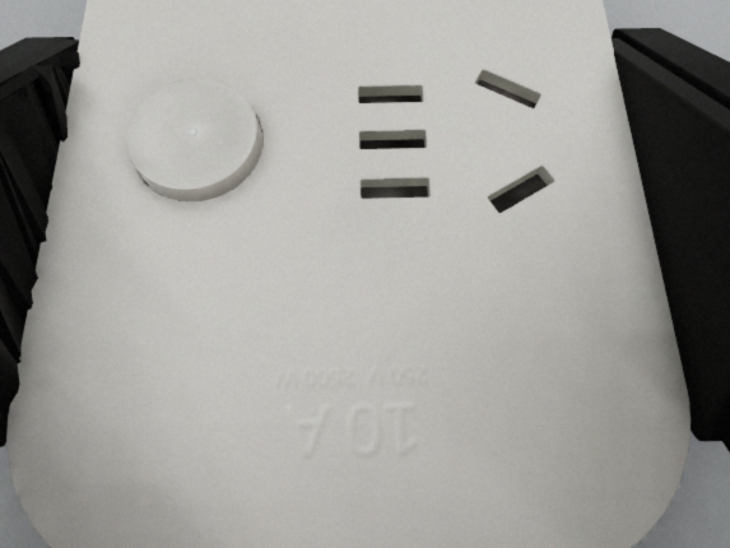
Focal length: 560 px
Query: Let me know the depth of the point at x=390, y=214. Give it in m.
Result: 0.062 meters
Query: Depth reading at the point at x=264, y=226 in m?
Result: 0.062 meters
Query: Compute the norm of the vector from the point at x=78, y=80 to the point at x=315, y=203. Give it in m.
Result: 0.034 meters
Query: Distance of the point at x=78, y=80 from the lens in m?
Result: 0.068 meters
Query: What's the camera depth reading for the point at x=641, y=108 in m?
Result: 0.063 meters
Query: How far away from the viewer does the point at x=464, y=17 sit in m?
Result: 0.071 meters
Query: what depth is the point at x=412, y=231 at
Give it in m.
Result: 0.061 meters
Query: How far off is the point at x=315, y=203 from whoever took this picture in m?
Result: 0.063 meters
